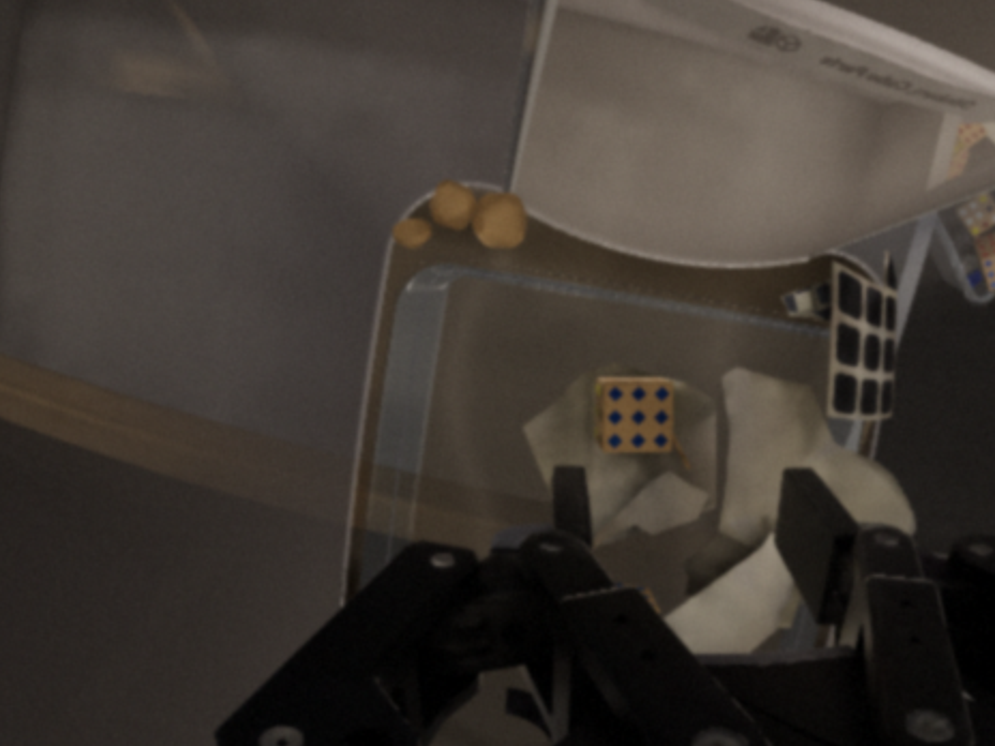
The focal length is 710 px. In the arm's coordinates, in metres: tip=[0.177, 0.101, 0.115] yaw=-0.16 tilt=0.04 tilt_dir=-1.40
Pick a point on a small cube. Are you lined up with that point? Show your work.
Small cube: at (640, 410)
Where the gripper would land: (625, 343)
Error right in the image ≈ 0.004 m
Error up in the image ≈ -0.018 m
Image right, in the arm's axes = (cos(yaw), sin(yaw)) = (cos(-0.16), sin(-0.16)) = (0.987, -0.159)
Image up, in the arm's axes = (-sin(yaw), cos(yaw)) = (0.159, 0.987)
Move = error right × image right + error up × image up = 0.004 × (0.987, -0.159) + (-0.018) × (0.159, 0.987) = (0.001, -0.018) m
New position = tip + move = (0.177, 0.101) + (0.001, -0.018) = (0.178, 0.083) m
Distance to move = √(0.001² + (-0.018)²) = 0.018 m
Lined up (within 0.02 m)? 0.018 < 0.02, so yes
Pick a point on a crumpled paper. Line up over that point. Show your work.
Crumpled paper: at (667, 494)
Where the gripper would land: (625, 343)
Error right in the image ≈ 0.021 m
Error up in the image ≈ -0.063 m
Image right, in the arm's axes = (cos(yaw), sin(yaw)) = (cos(-0.16), sin(-0.16)) = (0.987, -0.159)
Image up, in the arm's axes = (-sin(yaw), cos(yaw)) = (0.159, 0.987)
Move = error right × image right + error up × image up = 0.021 × (0.987, -0.159) + (-0.063) × (0.159, 0.987) = (0.011, -0.066) m
New position = tip + move = (0.177, 0.101) + (0.011, -0.066) = (0.188, 0.035) m
Distance to move = √(0.011² + (-0.066)²) = 0.067 m
Already lined up (within 0.02 m)? 0.067 ≥ 0.02, so no
